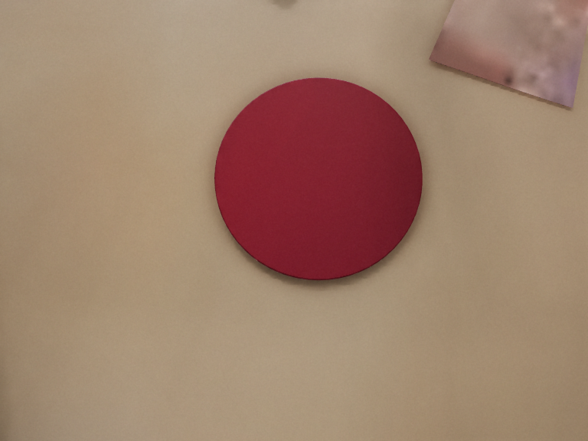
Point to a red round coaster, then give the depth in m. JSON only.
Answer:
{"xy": [311, 164], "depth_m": 0.195}

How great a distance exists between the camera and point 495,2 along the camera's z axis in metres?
0.20

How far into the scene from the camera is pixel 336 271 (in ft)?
0.62

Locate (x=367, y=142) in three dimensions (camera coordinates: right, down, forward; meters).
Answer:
(0.033, -0.035, 0.195)

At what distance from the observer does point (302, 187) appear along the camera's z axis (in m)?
0.19

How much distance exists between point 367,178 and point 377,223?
0.067ft

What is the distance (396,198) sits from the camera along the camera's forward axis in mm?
191

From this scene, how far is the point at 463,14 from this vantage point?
7.89 inches

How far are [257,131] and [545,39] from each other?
0.14 metres

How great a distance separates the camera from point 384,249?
0.19 meters

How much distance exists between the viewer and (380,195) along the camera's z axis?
19.1 centimetres

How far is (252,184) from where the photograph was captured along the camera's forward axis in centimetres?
19.6

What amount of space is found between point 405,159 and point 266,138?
0.207 feet

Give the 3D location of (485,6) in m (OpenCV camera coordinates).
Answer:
(0.088, -0.099, 0.200)
